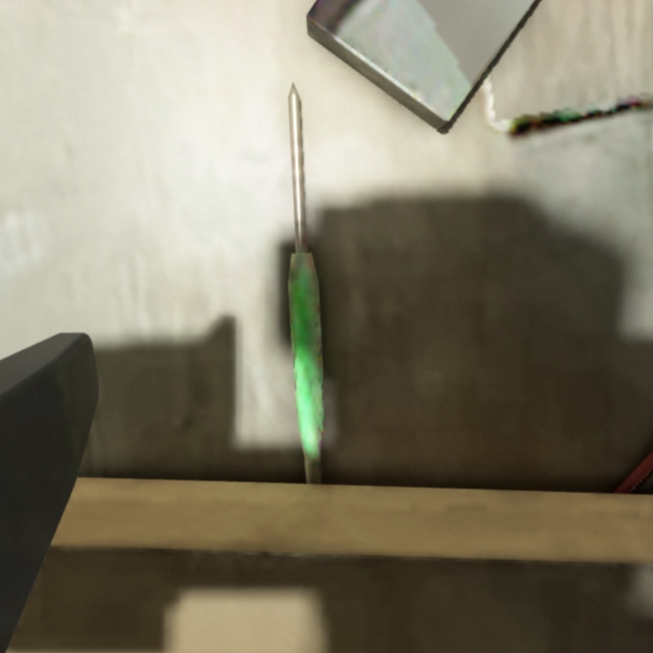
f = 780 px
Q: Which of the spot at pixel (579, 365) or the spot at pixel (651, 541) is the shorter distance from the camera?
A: the spot at pixel (651, 541)
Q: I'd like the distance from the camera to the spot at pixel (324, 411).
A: about 215 mm
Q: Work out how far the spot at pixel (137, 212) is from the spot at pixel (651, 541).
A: about 151 mm
